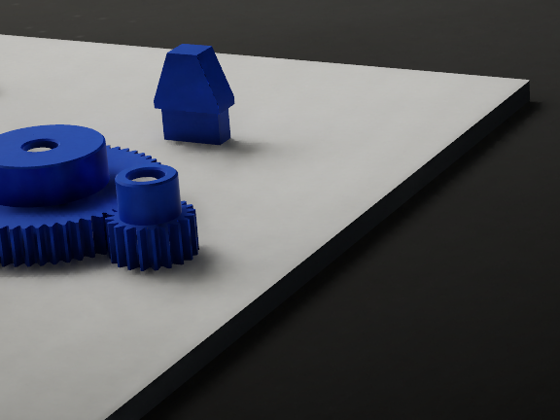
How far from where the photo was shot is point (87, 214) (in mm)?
534

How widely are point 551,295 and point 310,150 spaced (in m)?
0.111

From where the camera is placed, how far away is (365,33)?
2.366 ft

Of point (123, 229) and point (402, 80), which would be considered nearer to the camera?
point (123, 229)

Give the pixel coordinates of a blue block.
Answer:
(196, 76)

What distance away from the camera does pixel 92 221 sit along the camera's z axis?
0.533 m

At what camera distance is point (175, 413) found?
0.464 metres

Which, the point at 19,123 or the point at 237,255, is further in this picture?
the point at 19,123

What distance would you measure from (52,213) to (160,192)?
32 millimetres

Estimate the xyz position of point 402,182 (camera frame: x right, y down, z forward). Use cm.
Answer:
(3.2, -0.7, 56.8)

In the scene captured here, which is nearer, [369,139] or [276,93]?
[369,139]

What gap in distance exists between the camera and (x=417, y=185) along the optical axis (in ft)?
1.893

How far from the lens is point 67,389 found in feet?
1.523

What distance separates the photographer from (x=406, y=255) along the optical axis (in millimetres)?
538

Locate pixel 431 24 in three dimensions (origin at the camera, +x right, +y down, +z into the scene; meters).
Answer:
(0.051, -0.062, 0.725)

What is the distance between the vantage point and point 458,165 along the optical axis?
1.953 ft

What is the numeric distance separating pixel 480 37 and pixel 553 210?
0.159 metres

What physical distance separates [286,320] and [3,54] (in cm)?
23.3
